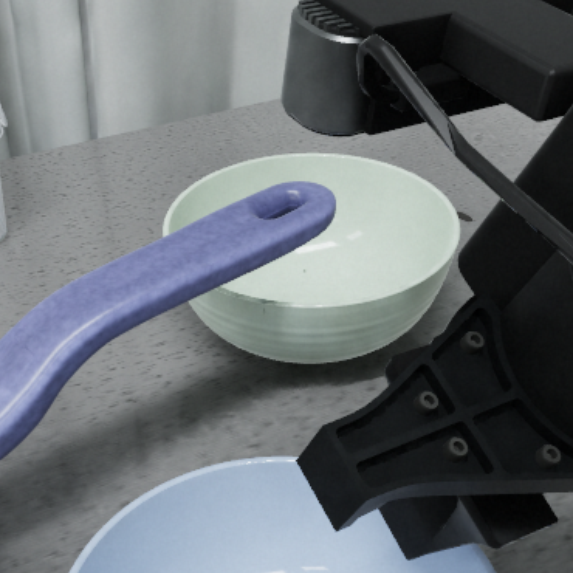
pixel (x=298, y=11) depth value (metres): 0.24
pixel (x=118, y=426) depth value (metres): 0.45
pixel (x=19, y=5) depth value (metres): 0.65
